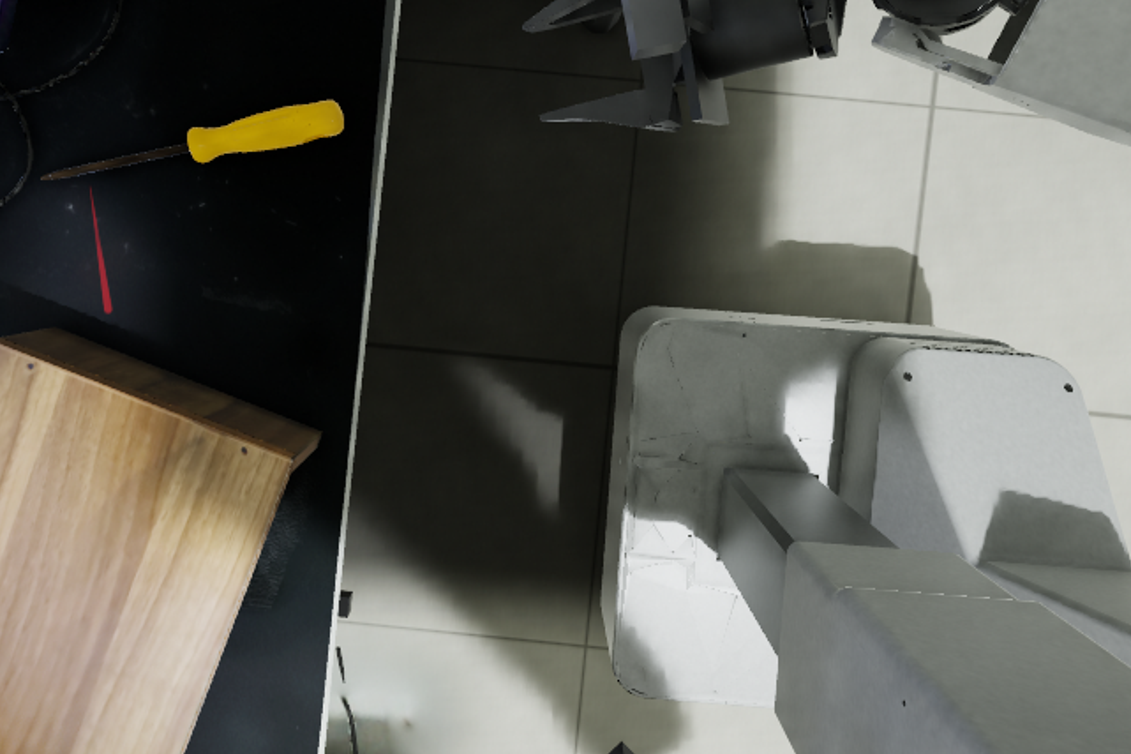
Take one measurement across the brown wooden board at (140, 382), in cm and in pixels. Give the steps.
Real span ≈ 21.1 cm
Edges: (16, 333), (312, 451)
Span in pixels = √((312 - 16)² + (451 - 333)²) = 319 px
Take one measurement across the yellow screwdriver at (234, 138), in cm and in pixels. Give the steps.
Real span ≈ 21.1 cm
Edges: (52, 180), (342, 114)
Span in pixels = √((342 - 52)² + (180 - 114)²) = 297 px
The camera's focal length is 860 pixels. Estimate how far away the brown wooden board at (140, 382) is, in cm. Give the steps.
Depth = focal length · real span / span in pixels = 860 · 21.1 / 319 = 56.9 cm
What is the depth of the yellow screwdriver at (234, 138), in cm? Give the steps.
Depth = focal length · real span / span in pixels = 860 · 21.1 / 297 = 61.1 cm
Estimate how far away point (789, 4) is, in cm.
42.2
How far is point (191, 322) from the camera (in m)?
0.617
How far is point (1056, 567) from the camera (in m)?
0.863
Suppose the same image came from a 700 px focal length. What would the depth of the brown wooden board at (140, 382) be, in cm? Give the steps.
Depth = focal length · real span / span in pixels = 700 · 21.1 / 319 = 46.3 cm
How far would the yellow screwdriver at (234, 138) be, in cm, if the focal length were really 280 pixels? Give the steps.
Depth = focal length · real span / span in pixels = 280 · 21.1 / 297 = 19.9 cm
